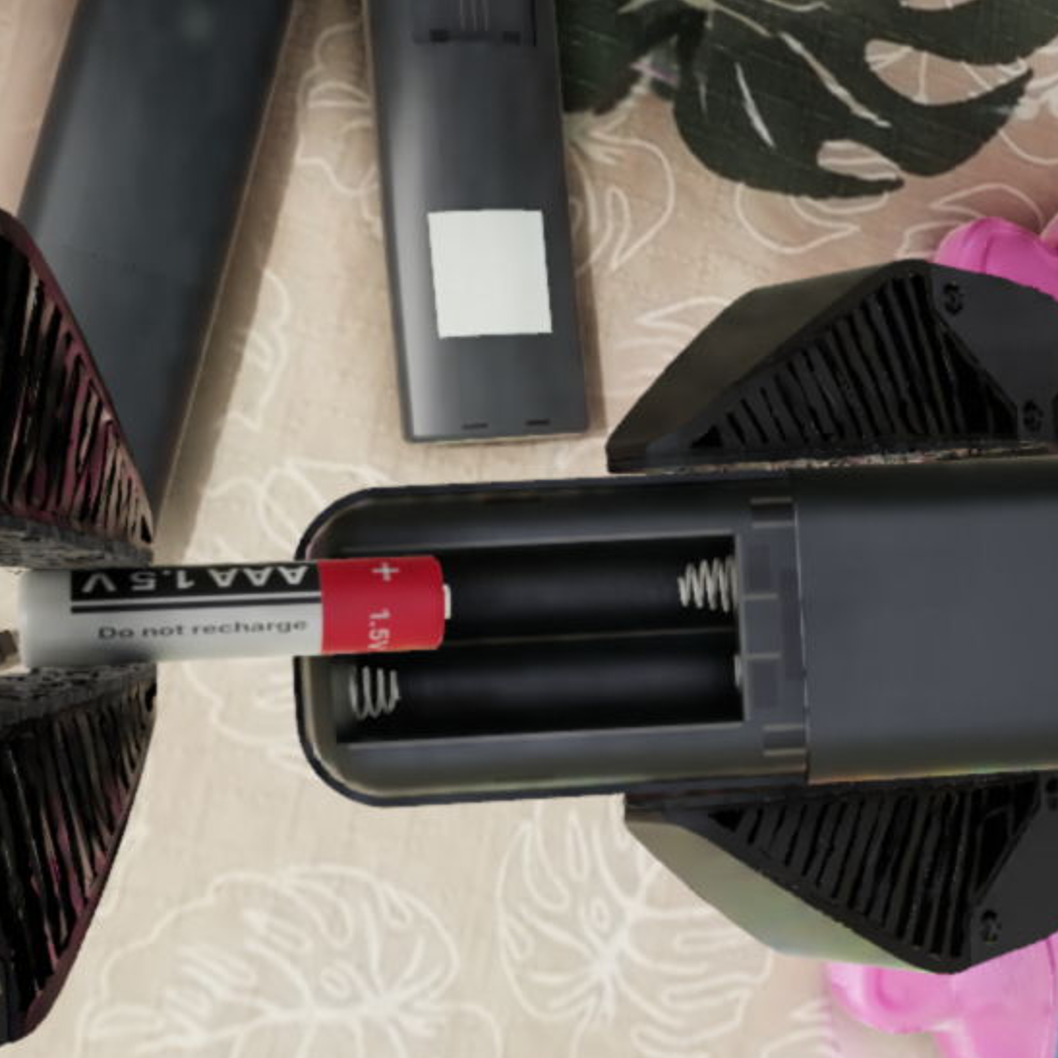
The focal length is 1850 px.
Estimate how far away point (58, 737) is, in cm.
16.0
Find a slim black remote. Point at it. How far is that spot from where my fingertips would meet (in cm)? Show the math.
Where the fingertips would meet: pixel (114, 615), depth ≈ 19.8 cm
Slim black remote: pixel (550, 646), depth ≈ 22.7 cm
Ahead = object depth − fingertip depth = 22.7 − 19.8 = 2.9 cm
Right of the fingertips ≈ 4.4 cm
Down from the fingertips ≈ 0.5 cm
Distance = √(ahead² + right² + down²) = √(2.9² + 4.4² + 0.5²) = 5.3 cm
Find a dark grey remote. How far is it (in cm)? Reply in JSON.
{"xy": [173, 157], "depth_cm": 41.8}
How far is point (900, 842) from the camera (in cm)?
24.5
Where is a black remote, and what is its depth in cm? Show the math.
Position in the image: (436, 184)
Opposite edges: (371, 109), (560, 93)
Size in the image = √((560 − 371)² + (109 − 93)²) = 190 px
True size ≈ 4.7 cm
Distance from the camera = focal length × true size / size in the image = 1850 × 4.7 / 190 = 45.8 cm
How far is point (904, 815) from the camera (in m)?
0.244
